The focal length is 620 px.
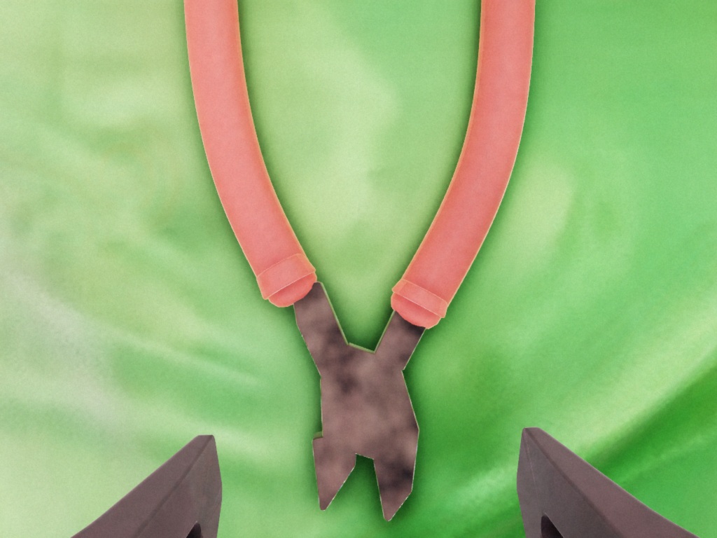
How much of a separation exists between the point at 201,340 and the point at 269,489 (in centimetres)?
5.1

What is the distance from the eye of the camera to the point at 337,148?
0.641 feet

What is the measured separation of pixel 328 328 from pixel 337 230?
0.032 metres

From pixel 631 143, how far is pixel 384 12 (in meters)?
0.088

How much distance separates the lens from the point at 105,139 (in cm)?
19.3

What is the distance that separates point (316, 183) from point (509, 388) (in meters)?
0.088

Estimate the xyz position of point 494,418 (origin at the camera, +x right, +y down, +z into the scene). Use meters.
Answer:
(0.042, 0.046, 0.192)

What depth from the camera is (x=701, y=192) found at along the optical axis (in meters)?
0.193

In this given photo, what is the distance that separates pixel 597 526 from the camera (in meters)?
0.077

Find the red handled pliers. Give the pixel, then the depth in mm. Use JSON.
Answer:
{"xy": [370, 422], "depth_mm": 183}

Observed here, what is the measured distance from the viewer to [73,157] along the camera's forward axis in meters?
0.190

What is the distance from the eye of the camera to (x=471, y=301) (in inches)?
7.62

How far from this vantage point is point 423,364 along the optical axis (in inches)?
7.61

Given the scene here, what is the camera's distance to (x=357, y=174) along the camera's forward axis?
195mm

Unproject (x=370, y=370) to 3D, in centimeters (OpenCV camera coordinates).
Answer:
(0.4, 3.0, 18.3)
